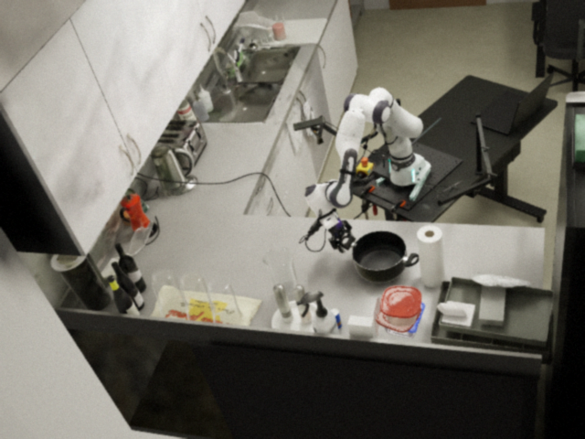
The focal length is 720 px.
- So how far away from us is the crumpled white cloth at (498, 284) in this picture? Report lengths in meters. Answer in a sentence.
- Measured from the camera, the crumpled white cloth at (498, 284) is 2.85 m away.
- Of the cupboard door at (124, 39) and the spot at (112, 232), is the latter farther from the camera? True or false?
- True.
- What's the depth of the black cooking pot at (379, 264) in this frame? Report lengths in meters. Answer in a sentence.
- From the viewpoint of this photo, the black cooking pot at (379, 264) is 3.29 m away.
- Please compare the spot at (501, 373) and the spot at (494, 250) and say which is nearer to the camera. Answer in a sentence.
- From the camera's viewpoint, the closer of the spot at (501, 373) and the spot at (494, 250) is the spot at (501, 373).
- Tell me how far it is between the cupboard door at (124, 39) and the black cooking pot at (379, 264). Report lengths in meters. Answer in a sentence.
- As the crow flies, the cupboard door at (124, 39) to the black cooking pot at (379, 264) is 1.53 m.
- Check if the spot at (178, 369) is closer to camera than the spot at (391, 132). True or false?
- False.
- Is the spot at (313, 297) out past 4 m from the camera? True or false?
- False.
